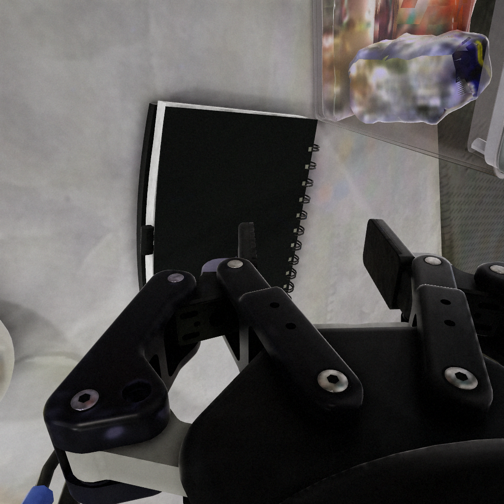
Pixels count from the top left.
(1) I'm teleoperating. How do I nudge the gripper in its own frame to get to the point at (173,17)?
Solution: Left: 2.7 inches, up: 3.6 inches and forward: 4.5 inches
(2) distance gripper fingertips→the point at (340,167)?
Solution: 8.9 inches
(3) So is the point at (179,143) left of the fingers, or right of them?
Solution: Left
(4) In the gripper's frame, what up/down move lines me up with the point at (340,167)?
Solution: Down: 1.1 inches
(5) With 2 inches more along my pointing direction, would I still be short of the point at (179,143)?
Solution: Yes
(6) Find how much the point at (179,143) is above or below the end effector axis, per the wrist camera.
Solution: Up: 0.9 inches
